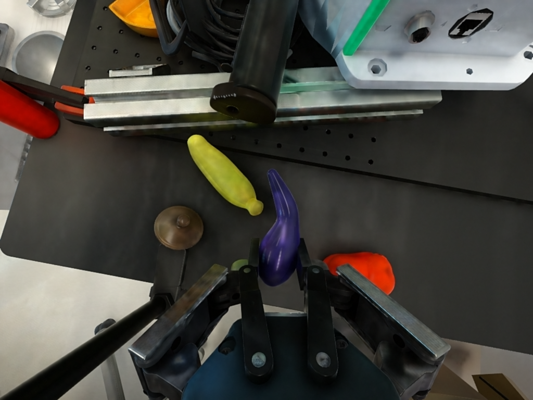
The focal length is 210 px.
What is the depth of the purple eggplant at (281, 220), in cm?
16.5
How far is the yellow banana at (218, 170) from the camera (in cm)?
19.8
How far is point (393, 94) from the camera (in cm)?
19.9
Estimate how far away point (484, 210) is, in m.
0.24
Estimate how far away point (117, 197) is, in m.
0.24
